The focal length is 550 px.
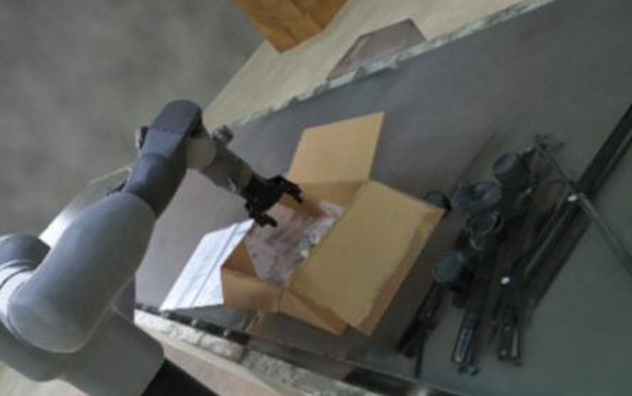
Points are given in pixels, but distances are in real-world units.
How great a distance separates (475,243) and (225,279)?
1.693 feet

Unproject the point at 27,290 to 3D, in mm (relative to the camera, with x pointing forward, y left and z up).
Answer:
(540, 290, -93)

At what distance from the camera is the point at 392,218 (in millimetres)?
883

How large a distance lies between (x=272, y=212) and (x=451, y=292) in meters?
0.496

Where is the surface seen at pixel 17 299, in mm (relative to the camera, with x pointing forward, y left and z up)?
(537, 298, -101)

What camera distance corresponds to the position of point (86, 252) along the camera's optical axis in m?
0.583

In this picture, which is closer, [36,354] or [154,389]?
[36,354]

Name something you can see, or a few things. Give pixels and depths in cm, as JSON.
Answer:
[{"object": "dark grey caster", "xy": [515, 174], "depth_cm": 82.5}, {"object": "black bar", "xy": [539, 253], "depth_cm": 73.3}, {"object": "brown cardboard box", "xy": [369, 272], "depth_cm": 85.0}]

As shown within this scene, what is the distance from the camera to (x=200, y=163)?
0.803 m

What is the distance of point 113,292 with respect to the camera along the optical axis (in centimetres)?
59.8

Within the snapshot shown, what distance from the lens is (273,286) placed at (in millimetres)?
895

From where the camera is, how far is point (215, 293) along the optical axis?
137.4 centimetres

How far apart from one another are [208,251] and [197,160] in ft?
2.810

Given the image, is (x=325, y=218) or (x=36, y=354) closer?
(x=36, y=354)

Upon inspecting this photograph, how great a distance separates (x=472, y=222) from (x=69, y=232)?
0.530 metres

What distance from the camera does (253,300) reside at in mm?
968

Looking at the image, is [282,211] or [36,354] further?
[282,211]

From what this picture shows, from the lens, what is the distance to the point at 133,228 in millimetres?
636
